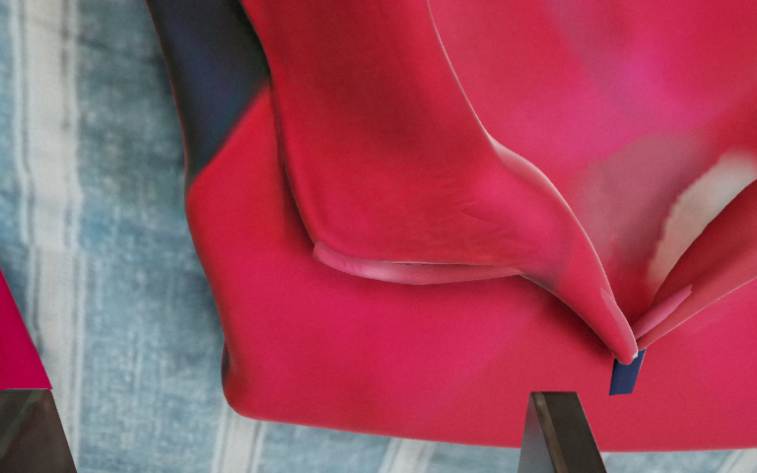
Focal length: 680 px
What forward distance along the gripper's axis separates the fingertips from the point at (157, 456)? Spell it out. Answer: thirteen centimetres
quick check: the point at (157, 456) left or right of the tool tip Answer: left
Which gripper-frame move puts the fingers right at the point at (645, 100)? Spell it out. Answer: right: eight centimetres, up: two centimetres, forward: eight centimetres
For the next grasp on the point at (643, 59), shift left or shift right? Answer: right
